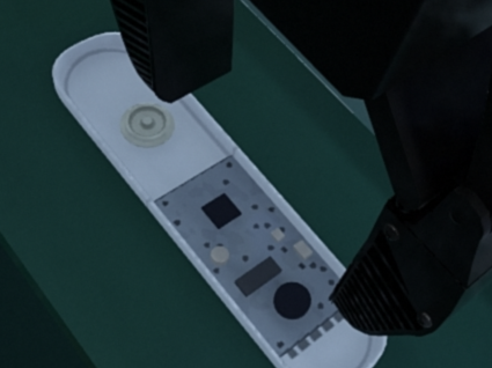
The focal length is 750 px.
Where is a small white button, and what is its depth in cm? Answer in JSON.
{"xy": [160, 120], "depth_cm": 25.9}
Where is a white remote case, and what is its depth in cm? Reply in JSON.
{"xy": [335, 366], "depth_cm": 22.7}
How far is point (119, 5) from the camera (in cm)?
20.0
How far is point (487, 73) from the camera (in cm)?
13.7
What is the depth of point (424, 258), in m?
0.142
